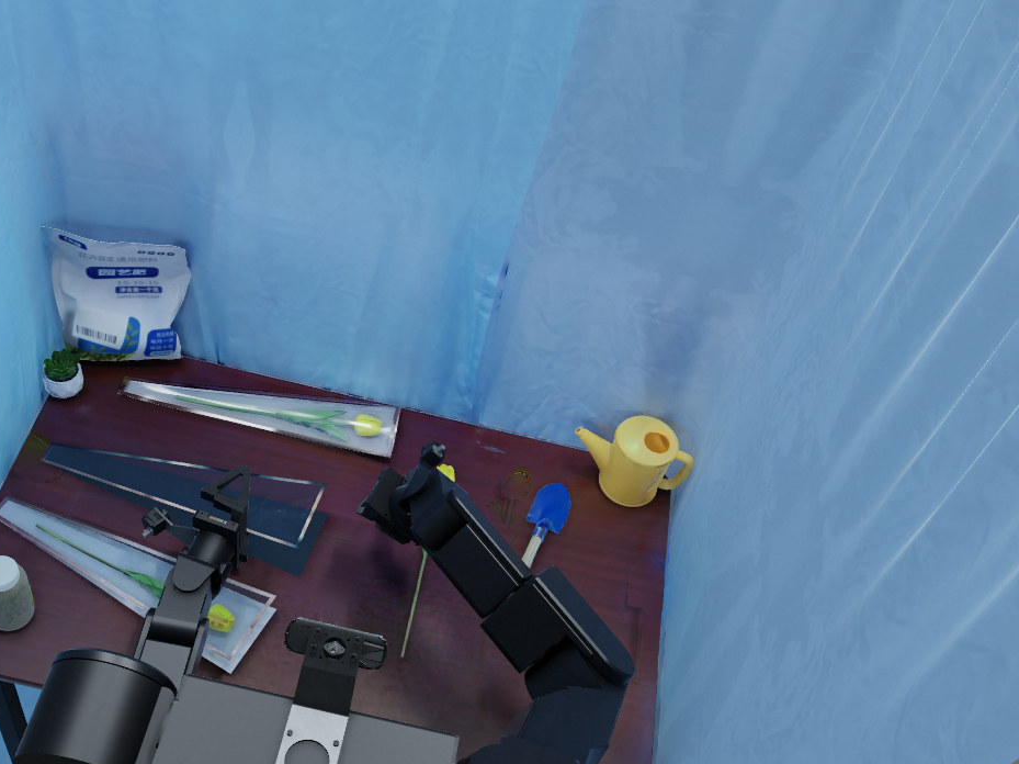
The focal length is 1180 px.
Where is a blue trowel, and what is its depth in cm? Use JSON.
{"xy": [543, 515], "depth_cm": 186.0}
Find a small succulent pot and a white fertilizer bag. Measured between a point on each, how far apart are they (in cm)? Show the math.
Small succulent pot: pixel (67, 366), depth ≈ 182.3 cm
White fertilizer bag: pixel (133, 288), depth ≈ 185.6 cm
Offset in the image plane ≈ 15.5 cm
Depth offset = 185.6 − 182.3 = 3.3 cm
Total distance = √(offset in the image plane² + depth offset²) = √(15.5² + 3.3²) = 15.8 cm
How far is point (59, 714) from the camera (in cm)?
104.8
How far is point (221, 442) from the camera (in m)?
1.857
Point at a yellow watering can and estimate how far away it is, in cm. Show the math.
Location: (641, 465)
Edges: (600, 471), (675, 435)
Size in the image = √((675 − 600)² + (471 − 435)²) = 83 px
Real size ≈ 13.3 cm
Depth = focal length × real size ÷ size in the image = 1180 × 13.3 ÷ 83 = 189.1 cm
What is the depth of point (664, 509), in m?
1.909
